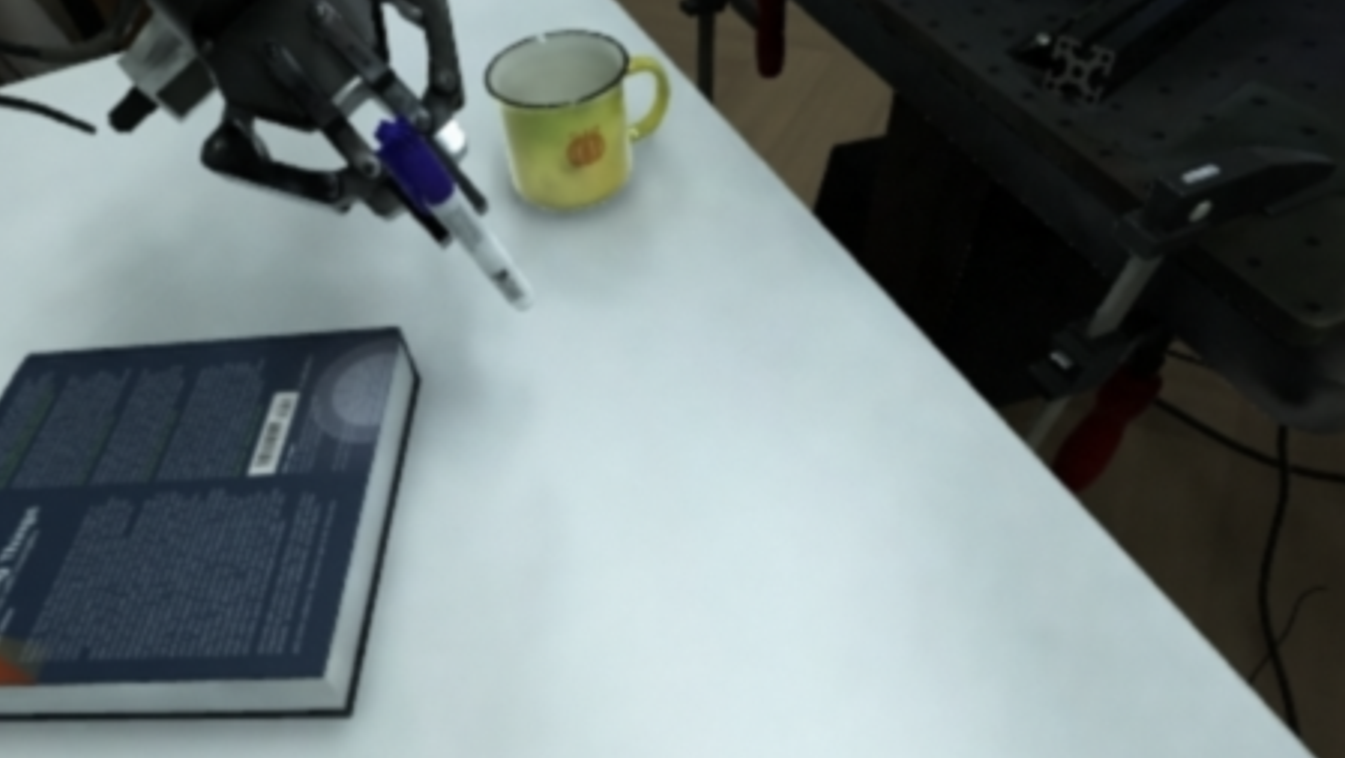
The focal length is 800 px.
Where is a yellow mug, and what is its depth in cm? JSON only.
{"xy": [585, 112], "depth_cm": 51.2}
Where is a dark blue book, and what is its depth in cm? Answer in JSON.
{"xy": [118, 591], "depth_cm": 37.0}
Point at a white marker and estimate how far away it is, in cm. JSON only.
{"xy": [459, 217], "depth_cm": 34.0}
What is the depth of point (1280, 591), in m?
1.06
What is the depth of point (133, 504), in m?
0.40
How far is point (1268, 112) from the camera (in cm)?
40.1
